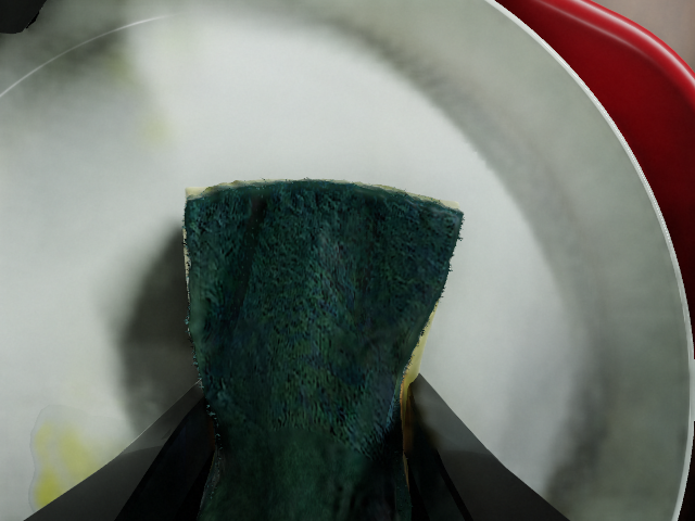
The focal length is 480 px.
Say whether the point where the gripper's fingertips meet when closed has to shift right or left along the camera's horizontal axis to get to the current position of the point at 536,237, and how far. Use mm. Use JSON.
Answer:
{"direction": "right", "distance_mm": 52}

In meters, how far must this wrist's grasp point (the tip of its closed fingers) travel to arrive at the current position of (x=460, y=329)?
0.039

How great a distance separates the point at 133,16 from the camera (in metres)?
0.109

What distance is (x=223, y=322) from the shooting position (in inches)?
2.98

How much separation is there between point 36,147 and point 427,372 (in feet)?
0.346

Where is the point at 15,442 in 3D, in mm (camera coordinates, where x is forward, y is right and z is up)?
(109, -75, -41)

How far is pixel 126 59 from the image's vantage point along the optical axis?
11.2 centimetres

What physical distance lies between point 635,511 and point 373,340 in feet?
0.236

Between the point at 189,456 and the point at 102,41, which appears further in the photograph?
the point at 102,41

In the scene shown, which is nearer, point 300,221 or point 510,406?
point 300,221

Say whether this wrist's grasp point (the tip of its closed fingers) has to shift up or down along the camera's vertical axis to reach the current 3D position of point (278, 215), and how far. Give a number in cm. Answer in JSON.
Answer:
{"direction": "up", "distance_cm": 3.5}

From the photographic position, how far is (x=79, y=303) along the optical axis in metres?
0.110

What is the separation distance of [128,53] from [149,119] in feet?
0.054

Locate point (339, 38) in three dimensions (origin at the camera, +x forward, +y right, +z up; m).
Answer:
(0.114, -0.002, 0.053)

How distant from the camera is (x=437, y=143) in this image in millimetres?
114

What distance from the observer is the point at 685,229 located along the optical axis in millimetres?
119

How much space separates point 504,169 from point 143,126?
0.282 ft

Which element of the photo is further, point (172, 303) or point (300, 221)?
point (172, 303)

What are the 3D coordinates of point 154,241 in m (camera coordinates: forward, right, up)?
(0.111, -0.045, 0.004)

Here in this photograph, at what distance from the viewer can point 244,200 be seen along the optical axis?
73mm

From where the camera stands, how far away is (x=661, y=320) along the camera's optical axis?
9.9 centimetres

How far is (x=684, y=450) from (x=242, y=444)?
85 millimetres

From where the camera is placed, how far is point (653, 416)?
10.0 centimetres

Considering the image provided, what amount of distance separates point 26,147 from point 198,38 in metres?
0.047

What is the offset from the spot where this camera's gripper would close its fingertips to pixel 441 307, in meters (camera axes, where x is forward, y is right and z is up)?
(0.015, 0.029, 0.017)
